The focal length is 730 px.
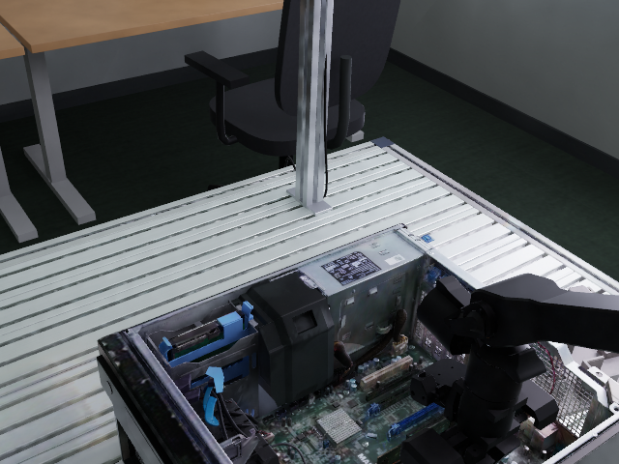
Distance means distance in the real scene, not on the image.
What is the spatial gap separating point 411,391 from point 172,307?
0.471 m

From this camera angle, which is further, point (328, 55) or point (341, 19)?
point (341, 19)

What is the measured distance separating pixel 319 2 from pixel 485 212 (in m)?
0.511

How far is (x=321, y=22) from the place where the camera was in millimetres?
1210

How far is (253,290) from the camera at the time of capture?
3.004 feet

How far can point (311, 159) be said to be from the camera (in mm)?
1333

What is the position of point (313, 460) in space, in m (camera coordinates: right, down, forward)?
(0.005, 0.275, 0.882)

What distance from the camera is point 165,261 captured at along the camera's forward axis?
4.061 feet

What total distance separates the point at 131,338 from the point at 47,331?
1.047ft

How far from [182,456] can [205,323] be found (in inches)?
8.88

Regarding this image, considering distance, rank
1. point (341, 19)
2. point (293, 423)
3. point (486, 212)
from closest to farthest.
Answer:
1. point (293, 423)
2. point (486, 212)
3. point (341, 19)

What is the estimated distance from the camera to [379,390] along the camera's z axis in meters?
0.967

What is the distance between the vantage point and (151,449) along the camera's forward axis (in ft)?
2.404

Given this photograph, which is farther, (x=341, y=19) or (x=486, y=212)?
(x=341, y=19)

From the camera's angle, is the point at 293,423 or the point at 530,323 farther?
the point at 293,423

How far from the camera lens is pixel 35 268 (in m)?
1.211

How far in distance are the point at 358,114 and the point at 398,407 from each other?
171.8 centimetres

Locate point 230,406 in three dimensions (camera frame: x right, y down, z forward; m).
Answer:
(-0.091, 0.201, 0.847)

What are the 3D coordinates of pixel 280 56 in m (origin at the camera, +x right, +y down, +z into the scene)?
(-0.083, -0.510, 2.133)

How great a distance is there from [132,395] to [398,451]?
0.321 metres

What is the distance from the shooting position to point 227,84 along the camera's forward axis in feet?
7.315

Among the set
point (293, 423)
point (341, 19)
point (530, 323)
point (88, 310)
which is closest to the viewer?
point (530, 323)

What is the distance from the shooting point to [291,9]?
6.676 feet
